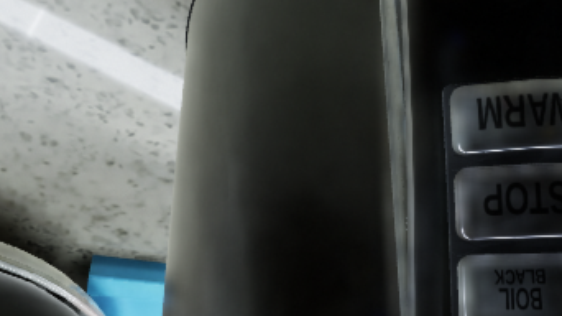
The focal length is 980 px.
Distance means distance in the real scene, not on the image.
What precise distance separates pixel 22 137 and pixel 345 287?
24.8cm

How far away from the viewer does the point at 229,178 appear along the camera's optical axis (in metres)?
0.23

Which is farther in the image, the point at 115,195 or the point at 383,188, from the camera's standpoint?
the point at 115,195

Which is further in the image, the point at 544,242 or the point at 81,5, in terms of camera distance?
the point at 81,5

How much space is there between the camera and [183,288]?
223mm

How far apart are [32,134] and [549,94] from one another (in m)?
0.32

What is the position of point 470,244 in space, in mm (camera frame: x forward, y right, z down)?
(113, 22, 10)

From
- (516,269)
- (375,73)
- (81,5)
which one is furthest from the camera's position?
(81,5)

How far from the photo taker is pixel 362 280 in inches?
7.23

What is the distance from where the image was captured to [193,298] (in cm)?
21.5

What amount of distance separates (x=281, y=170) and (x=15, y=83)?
199 mm

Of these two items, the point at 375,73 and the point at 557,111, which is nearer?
the point at 557,111

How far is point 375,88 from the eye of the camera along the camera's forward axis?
0.703 feet

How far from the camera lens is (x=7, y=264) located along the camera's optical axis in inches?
15.90

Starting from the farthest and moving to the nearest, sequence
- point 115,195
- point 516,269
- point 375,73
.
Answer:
point 115,195 > point 375,73 > point 516,269

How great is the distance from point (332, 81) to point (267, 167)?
25 millimetres

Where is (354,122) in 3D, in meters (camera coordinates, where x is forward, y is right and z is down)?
(0.210, 0.016, -0.008)

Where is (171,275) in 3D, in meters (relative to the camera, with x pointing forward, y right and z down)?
(0.237, -0.026, 0.028)

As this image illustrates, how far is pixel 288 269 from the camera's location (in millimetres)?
194

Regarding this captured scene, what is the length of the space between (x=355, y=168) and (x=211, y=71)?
7.4 cm

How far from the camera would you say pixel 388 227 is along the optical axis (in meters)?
0.19

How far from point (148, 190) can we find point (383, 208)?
24.2 cm

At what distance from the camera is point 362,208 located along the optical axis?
0.19m
